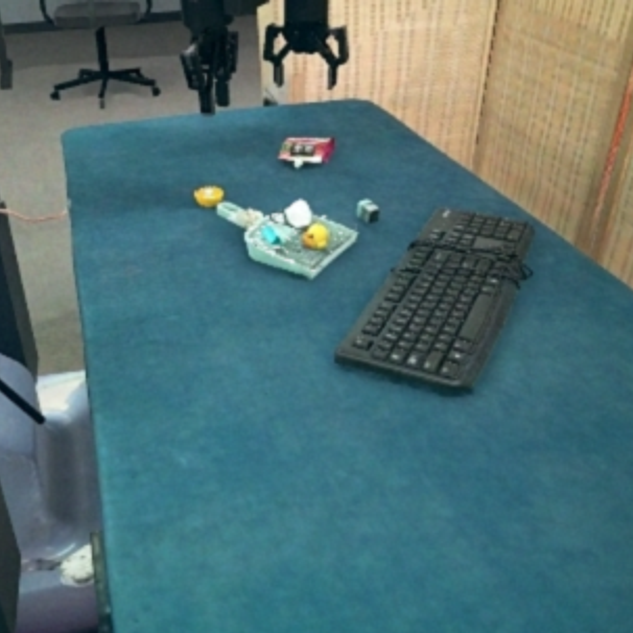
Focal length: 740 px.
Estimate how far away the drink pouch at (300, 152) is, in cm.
143.8
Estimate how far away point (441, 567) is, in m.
0.61
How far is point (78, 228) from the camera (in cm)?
117.2
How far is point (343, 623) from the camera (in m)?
0.57
